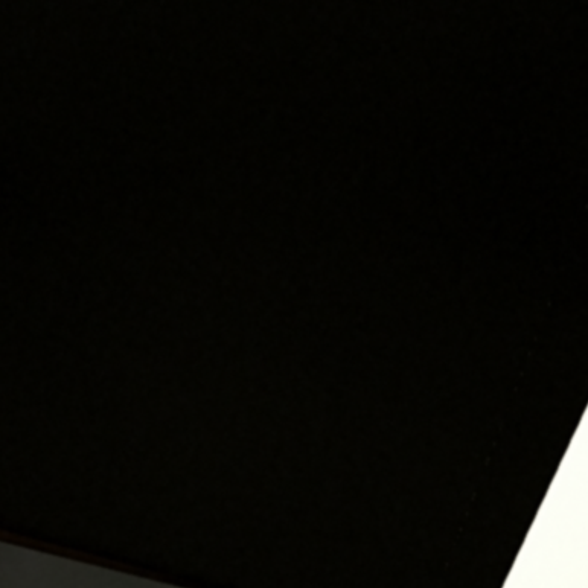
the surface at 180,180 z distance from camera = 2.5 m
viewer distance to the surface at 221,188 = 2.5 m
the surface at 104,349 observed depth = 2.9 m
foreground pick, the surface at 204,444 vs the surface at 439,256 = the surface at 439,256
